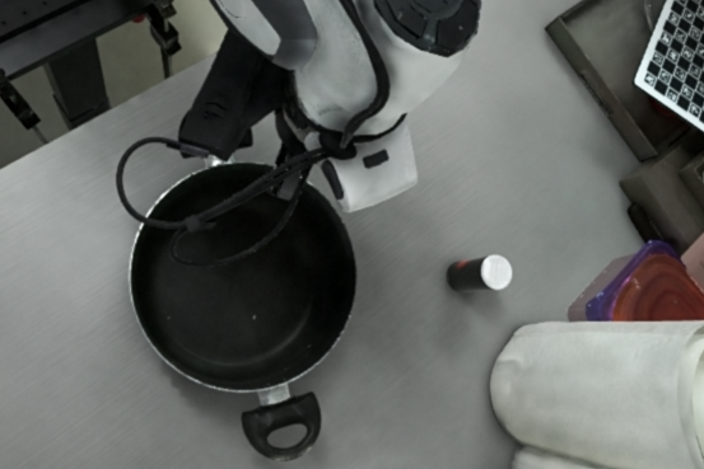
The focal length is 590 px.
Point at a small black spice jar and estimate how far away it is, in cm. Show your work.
Pixel: (458, 277)
Opposite edges: (466, 260), (471, 290)
Apparent span = √((471 - 466)² + (290 - 260)²) = 30 px
True span ≈ 3.8 cm
Distance from the camera = focal length × true span / apparent span = 590 × 3.8 / 30 = 74.7 cm
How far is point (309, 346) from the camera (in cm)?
68.6
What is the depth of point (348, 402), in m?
0.719
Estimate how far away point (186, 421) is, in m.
0.670
